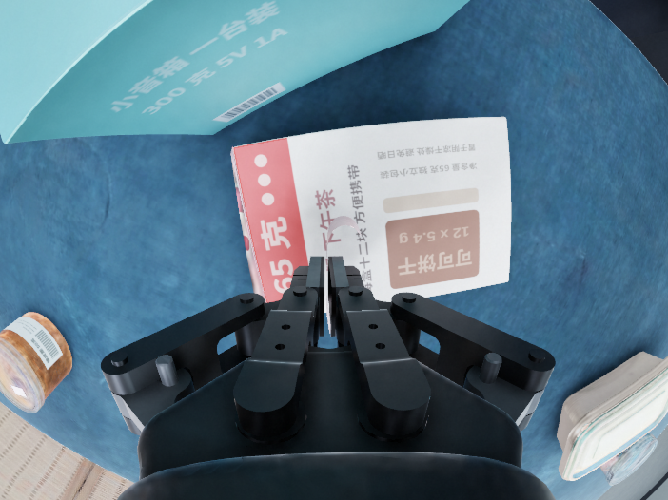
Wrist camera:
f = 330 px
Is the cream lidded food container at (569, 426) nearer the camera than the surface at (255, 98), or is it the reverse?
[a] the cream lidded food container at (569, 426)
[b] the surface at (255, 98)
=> b
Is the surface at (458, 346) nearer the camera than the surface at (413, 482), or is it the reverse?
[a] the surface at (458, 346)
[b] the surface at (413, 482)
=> b
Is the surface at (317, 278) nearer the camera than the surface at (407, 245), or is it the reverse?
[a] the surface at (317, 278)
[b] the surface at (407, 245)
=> a
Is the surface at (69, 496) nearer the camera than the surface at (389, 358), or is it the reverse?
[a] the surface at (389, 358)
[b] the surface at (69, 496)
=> a
